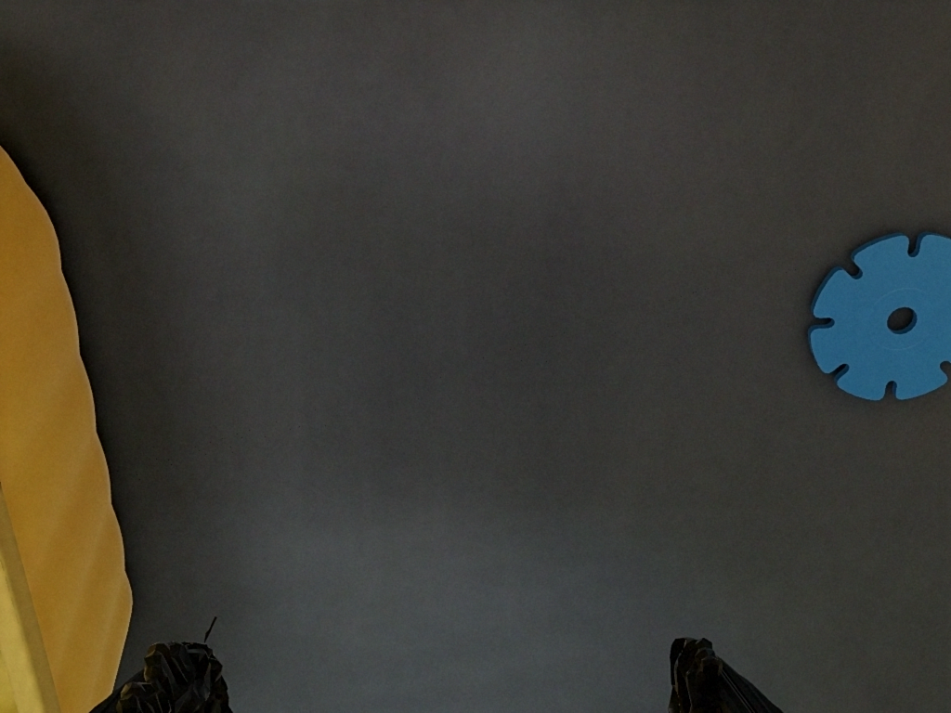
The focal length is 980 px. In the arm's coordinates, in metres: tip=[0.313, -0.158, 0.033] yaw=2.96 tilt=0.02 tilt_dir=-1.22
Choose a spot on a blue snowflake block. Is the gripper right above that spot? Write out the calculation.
Blue snowflake block: pixel (901, 287)
Spot straight below the gripper: (461, 322)
Gap right in the image ~ 0.080 m
Gap up in the image ~ 0.010 m
Image right, in the arm's axes = (cos(yaw), sin(yaw)) = (cos(2.96), sin(2.96)) = (-0.984, 0.181)
Image up, in the arm's axes = (-sin(yaw), cos(yaw)) = (-0.181, -0.984)
Move = gap right * image right + gap up * image up = 0.080 * (-0.984, 0.181) + 0.010 * (-0.181, -0.984) = (-0.081, 0.005) m
New position = tip + move = (0.313, -0.158) + (-0.081, 0.005) = (0.232, -0.153) m
Length of the move = sqrt((-0.081)**2 + 0.005**2) = 0.081 m
Lined up (within 0.02 m)? 0.081 >= 0.02, so no
